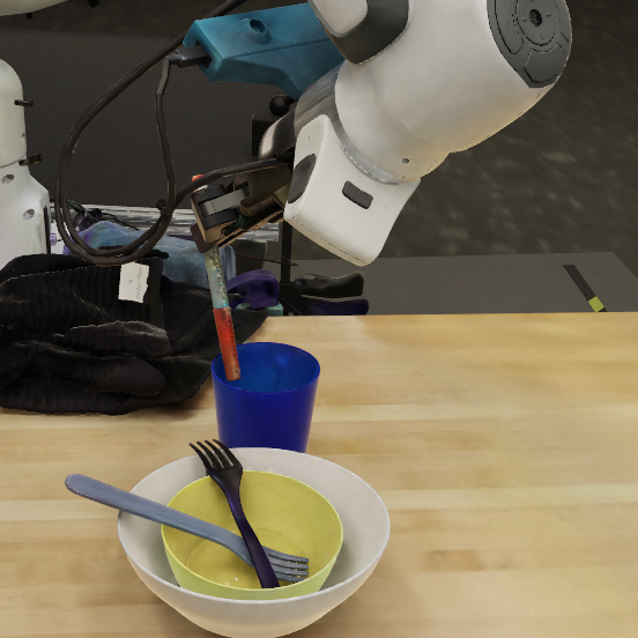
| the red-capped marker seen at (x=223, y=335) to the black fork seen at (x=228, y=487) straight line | 14.9 cm |
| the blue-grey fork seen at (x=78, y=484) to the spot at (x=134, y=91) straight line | 137.5 cm |
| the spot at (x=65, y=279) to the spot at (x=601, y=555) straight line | 53.5 cm |
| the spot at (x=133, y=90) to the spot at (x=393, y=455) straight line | 120.6 cm |
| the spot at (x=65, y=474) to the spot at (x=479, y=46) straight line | 50.8 cm |
